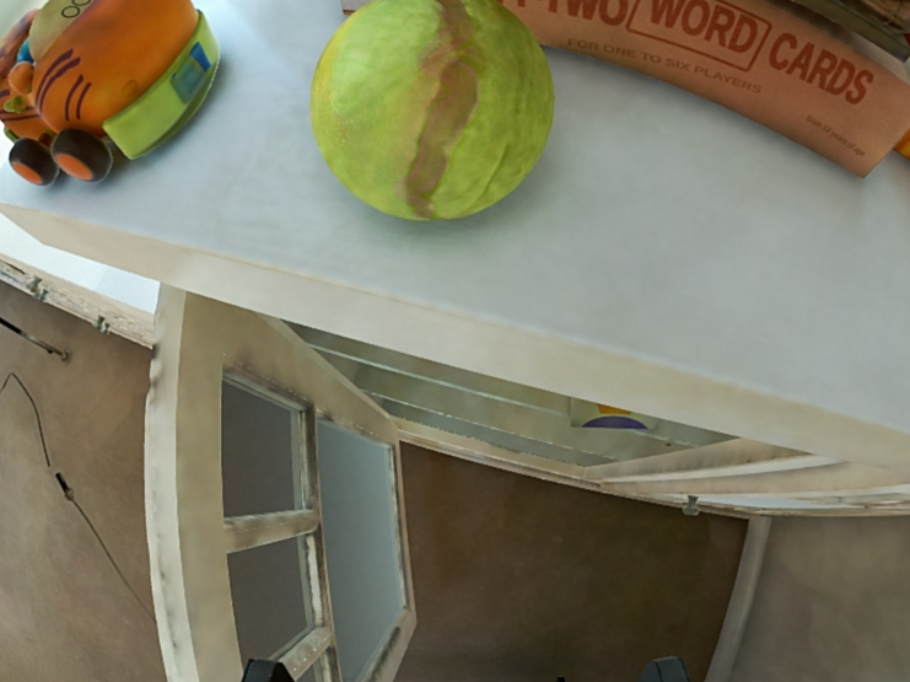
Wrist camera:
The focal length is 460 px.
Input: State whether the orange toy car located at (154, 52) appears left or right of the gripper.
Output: Left
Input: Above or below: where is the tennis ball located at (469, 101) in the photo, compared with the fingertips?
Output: Above
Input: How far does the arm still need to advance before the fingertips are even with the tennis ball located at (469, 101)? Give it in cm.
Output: Roughly 3.4 cm
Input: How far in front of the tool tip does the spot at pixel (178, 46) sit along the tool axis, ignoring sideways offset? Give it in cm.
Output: Roughly 10.4 cm
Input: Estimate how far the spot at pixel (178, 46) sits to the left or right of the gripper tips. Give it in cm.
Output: 11.4 cm left
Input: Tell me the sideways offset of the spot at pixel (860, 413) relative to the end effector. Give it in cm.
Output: 13.2 cm right
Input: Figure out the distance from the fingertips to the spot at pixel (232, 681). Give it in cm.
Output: Roughly 23.1 cm
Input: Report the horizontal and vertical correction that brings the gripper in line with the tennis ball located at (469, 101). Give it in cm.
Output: 0.1 cm right; 12.1 cm up
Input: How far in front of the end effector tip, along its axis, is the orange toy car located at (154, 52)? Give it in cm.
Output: Roughly 9.1 cm
